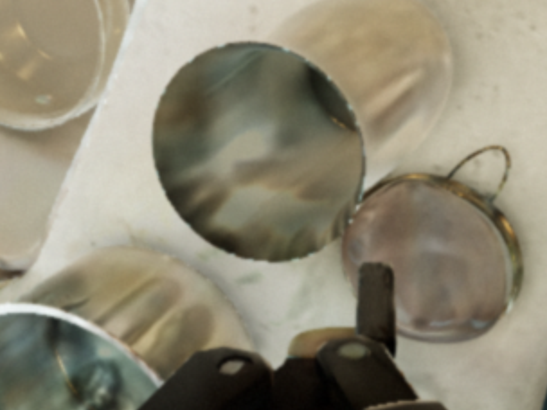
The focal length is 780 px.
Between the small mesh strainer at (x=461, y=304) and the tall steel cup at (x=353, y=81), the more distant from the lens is the small mesh strainer.
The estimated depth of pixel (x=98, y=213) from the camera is 513 mm.
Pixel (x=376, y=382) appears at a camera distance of 114 mm.
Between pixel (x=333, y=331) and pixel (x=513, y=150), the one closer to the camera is pixel (x=333, y=331).
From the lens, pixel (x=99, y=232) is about 518 mm away.
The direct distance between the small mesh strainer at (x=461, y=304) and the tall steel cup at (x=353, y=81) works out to 158 mm.
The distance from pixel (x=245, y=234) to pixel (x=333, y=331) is 154 mm.
